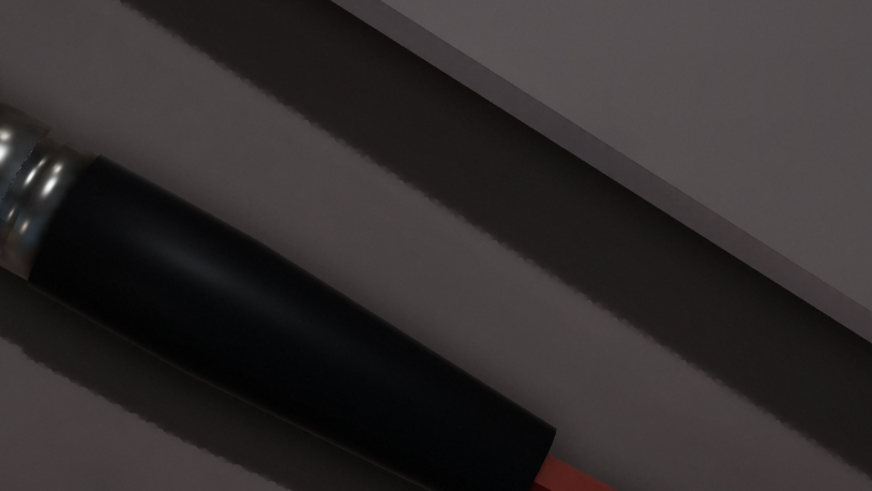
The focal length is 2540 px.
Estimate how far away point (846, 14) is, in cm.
35.9
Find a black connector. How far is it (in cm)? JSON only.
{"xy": [123, 233], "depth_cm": 34.5}
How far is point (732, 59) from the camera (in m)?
0.355
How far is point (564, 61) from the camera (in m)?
0.352
